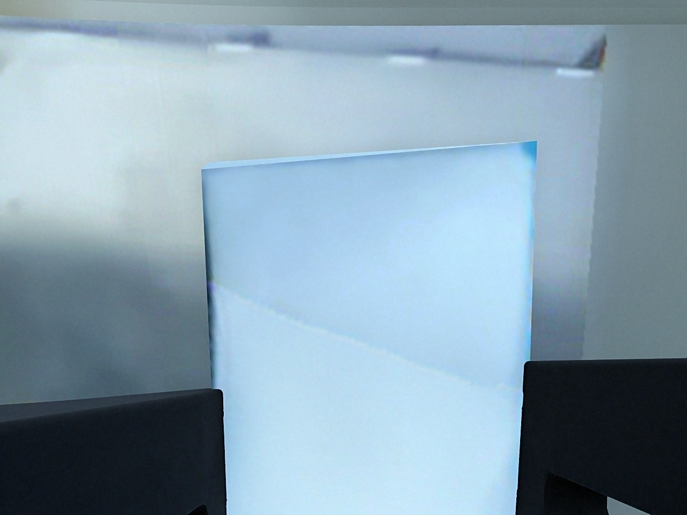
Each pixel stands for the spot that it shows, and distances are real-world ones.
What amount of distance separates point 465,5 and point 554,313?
42 mm

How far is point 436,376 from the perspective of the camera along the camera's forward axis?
0.081 m

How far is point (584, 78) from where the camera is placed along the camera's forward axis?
0.295ft

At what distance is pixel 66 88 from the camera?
90 mm

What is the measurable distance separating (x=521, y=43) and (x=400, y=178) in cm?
2.5

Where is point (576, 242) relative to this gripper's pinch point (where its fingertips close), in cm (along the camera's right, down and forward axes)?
(2.5, -2.1, 0.7)

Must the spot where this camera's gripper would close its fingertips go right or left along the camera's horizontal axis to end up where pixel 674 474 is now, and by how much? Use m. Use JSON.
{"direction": "right", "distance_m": 0.017}

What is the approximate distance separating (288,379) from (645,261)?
0.148 ft

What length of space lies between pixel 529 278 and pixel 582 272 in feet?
0.065

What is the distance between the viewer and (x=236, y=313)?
8.0 cm

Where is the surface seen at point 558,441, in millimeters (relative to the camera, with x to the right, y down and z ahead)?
(18, 16, 68)

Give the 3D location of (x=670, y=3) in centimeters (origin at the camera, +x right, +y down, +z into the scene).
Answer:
(4.3, -3.3, 10.5)

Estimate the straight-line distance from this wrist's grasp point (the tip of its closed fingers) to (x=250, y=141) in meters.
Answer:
0.035

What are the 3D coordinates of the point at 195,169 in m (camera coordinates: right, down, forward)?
(-0.017, -0.010, 0.092)

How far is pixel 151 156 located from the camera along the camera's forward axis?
92 millimetres

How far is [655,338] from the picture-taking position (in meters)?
0.098

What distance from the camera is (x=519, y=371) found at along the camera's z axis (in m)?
0.081

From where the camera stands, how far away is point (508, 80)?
9.0 centimetres

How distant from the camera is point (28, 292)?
0.096 meters

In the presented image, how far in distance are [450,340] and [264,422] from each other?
21 millimetres
